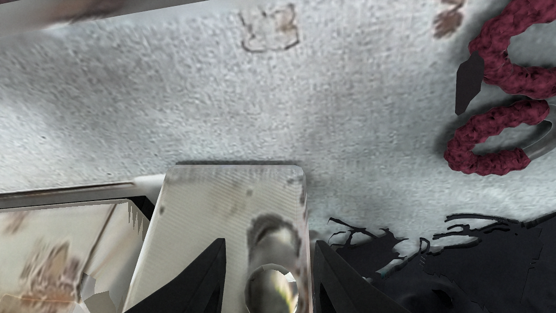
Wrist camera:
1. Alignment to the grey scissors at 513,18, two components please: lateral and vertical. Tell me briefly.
Shift 0.076 m to the right and 0.079 m up.
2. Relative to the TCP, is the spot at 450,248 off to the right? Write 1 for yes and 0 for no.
1
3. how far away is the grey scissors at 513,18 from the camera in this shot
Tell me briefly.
The depth is 0.095 m.
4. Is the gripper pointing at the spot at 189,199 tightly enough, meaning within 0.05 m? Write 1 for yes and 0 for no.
1
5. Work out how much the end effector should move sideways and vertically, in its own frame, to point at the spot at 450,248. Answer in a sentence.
It's 0.137 m to the right and 0.082 m down in the gripper's frame.
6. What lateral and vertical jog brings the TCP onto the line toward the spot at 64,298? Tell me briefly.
Correction is 0.092 m to the left and 0.035 m down.
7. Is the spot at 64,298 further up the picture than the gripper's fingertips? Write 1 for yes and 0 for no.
0.
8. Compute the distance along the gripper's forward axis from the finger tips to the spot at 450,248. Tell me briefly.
Estimated 0.094 m.
